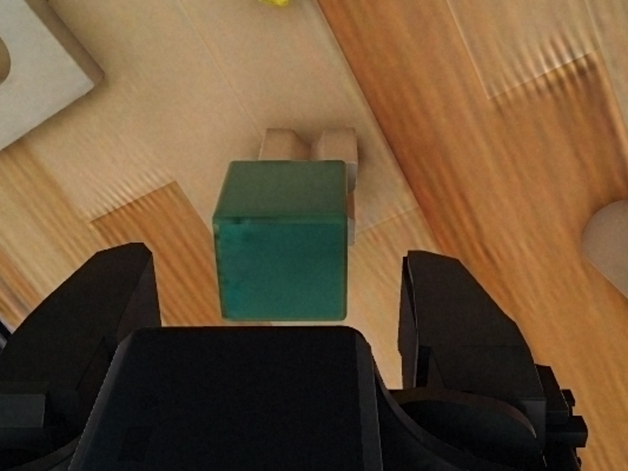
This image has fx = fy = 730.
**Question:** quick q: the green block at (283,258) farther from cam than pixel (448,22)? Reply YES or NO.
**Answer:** NO

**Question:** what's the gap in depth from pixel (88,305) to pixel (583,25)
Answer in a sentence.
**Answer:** Depth difference is 6.1 cm.

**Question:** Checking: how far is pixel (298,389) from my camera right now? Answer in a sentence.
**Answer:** It's roughly 7.4 cm from the lens.

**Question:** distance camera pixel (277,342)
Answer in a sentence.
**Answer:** It's 8.1 cm away.

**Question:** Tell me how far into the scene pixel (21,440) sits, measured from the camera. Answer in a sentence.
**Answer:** It's 10.8 cm away.

